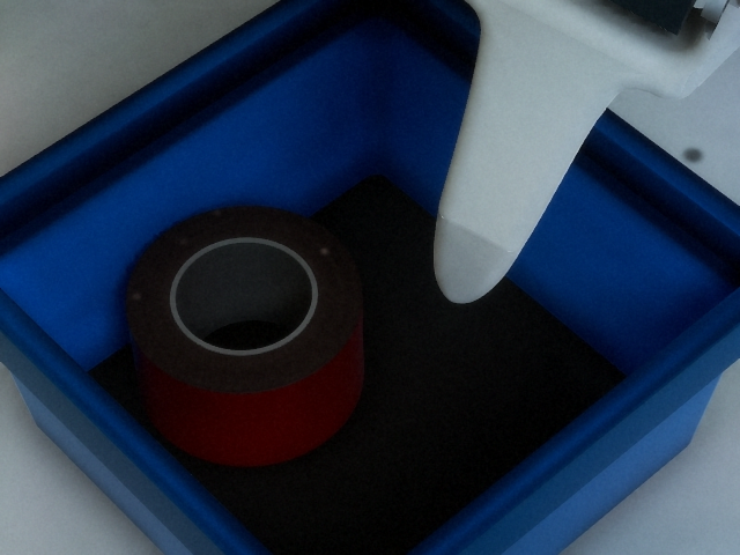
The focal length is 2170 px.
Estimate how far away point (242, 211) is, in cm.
42.1
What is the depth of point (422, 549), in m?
0.34
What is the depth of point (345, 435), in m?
0.42
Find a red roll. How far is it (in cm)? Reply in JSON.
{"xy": [258, 411], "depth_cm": 39.9}
